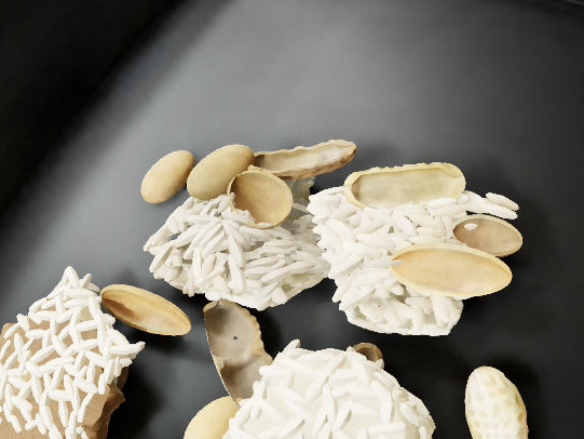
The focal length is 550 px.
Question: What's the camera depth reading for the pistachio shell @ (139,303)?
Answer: Roughly 10.5 cm

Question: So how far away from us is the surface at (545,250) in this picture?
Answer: Roughly 10.3 cm

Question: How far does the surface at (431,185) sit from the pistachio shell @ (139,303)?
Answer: Roughly 6.1 cm

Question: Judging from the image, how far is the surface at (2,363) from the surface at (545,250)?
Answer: Roughly 11.2 cm

